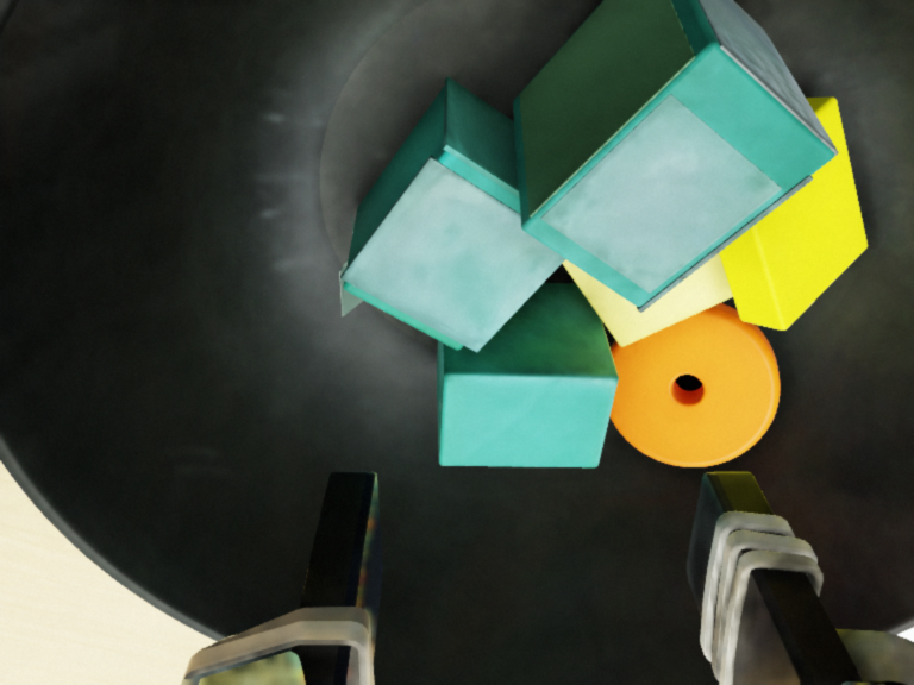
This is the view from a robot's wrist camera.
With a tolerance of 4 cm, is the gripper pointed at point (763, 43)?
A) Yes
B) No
B
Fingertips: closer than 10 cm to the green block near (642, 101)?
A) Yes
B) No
A
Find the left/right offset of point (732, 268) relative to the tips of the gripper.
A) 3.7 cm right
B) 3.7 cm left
A
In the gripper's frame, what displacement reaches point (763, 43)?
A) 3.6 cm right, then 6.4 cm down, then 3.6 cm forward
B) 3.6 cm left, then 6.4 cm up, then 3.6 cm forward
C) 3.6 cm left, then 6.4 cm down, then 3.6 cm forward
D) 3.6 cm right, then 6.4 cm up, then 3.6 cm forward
D
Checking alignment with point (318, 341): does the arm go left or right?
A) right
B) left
B
